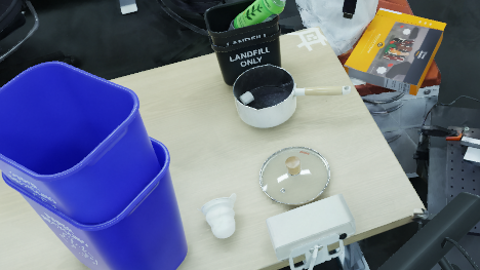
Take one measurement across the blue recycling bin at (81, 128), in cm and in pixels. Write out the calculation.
Real size ≈ 22.8 cm
Edges: (24, 188), (115, 83)
Apparent size = √((115 - 24)² + (188 - 83)²) = 139 px
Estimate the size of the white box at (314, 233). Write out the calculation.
Real size ≈ 17.8 cm
Edges: (273, 247), (354, 220)
Apparent size = √((354 - 273)² + (247 - 220)²) = 85 px
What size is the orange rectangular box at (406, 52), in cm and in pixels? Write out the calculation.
Real size ≈ 25.8 cm
Edges: (360, 40), (432, 60)
Apparent size = √((432 - 360)² + (60 - 40)²) = 75 px
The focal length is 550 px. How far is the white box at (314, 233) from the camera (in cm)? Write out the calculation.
Distance from the camera = focal length · real size / apparent size = 550 · 17.8 / 85 = 115.2 cm
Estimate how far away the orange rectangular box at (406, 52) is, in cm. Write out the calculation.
Distance from the camera = focal length · real size / apparent size = 550 · 25.8 / 75 = 189.2 cm
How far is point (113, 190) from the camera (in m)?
0.90
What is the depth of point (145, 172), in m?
0.95
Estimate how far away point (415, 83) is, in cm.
173.4
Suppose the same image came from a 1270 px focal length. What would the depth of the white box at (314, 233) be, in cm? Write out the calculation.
Distance from the camera = focal length · real size / apparent size = 1270 · 17.8 / 85 = 266.0 cm
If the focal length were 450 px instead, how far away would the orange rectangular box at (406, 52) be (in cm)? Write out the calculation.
Distance from the camera = focal length · real size / apparent size = 450 · 25.8 / 75 = 154.8 cm
